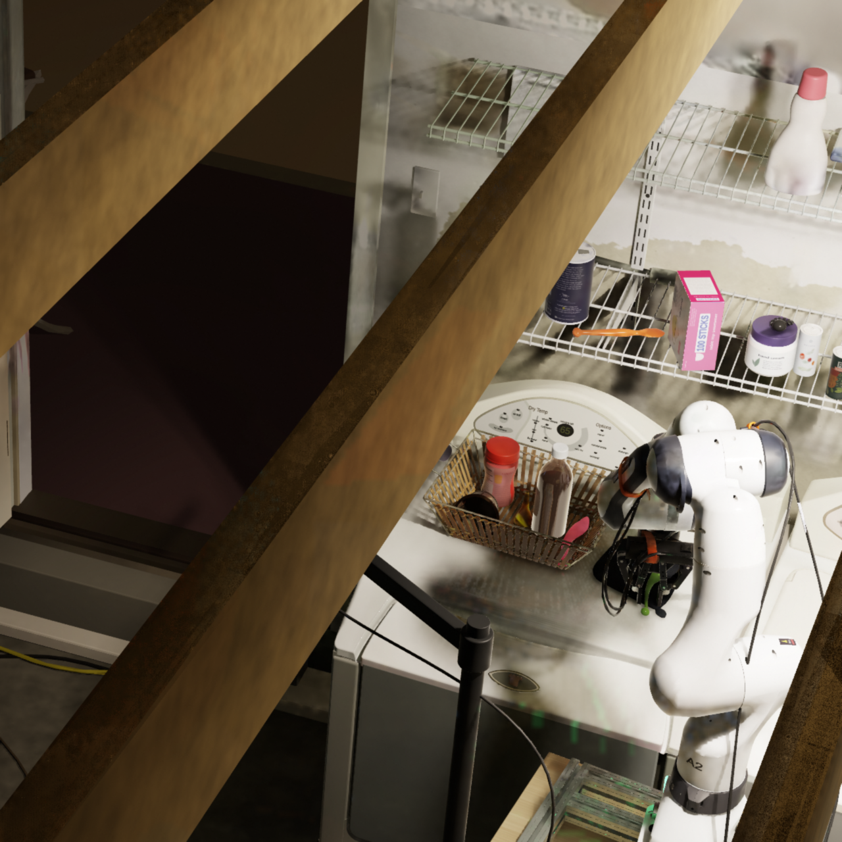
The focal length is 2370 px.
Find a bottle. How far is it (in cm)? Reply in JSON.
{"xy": [556, 505], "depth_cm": 436.6}
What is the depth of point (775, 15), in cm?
431.2
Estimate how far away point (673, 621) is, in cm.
424.7
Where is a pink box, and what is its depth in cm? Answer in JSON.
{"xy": [695, 308], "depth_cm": 429.2}
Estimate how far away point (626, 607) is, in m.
4.271
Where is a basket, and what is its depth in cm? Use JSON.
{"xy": [593, 533], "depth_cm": 438.1}
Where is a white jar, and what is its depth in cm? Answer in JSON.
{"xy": [778, 356], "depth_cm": 433.5}
